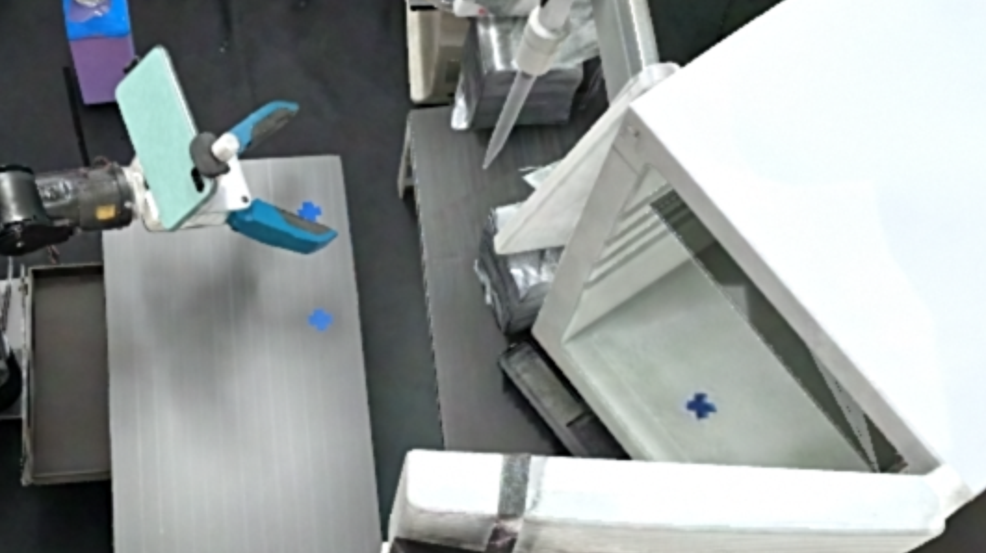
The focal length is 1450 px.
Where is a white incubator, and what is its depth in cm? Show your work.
Pixel: (873, 199)
Edges: (620, 126), (943, 528)
Size in the image = sqrt((943 - 620)^2 + (528 - 126)^2) = 516 px
True size ≈ 34.4 cm
Distance from the camera = focal length * true size / size in the image = 1450 * 34.4 / 516 = 96.7 cm
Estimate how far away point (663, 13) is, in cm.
177.1
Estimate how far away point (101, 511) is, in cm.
151.6
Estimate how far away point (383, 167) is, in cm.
167.5
